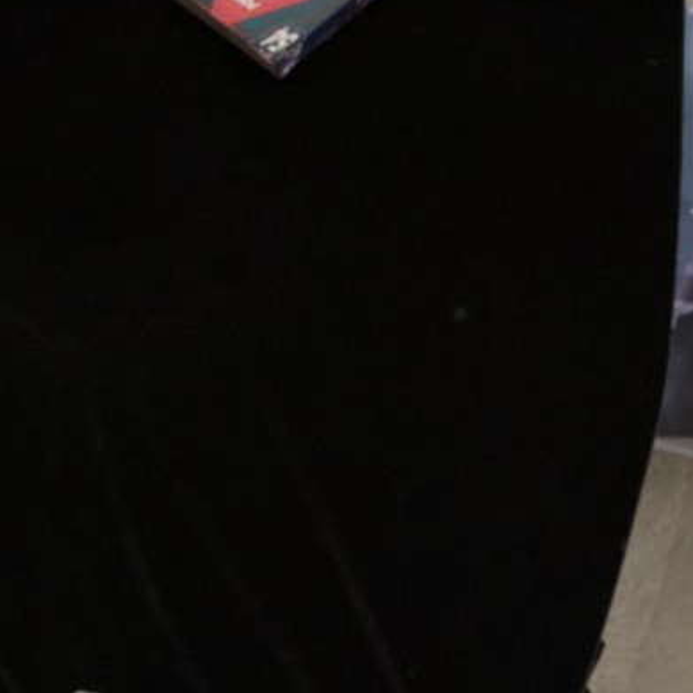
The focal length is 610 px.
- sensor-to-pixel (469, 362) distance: 29.3 cm
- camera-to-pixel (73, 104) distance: 32.0 cm
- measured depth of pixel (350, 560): 28.3 cm
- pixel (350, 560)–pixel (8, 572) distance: 18.8 cm
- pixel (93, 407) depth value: 29.7 cm
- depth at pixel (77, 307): 30.4 cm
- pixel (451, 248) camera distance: 30.1 cm
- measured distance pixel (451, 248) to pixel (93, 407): 20.0 cm
